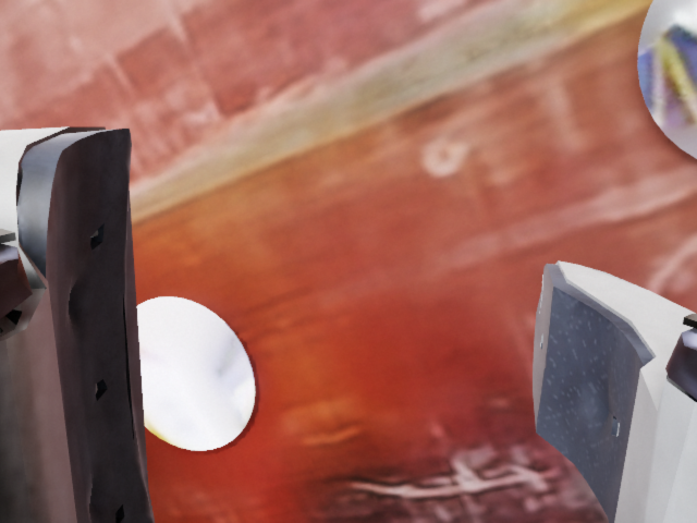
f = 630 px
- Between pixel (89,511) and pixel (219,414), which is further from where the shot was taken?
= pixel (219,414)
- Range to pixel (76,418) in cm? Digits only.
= 6.7
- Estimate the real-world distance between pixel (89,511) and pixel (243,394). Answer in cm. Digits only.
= 12.1
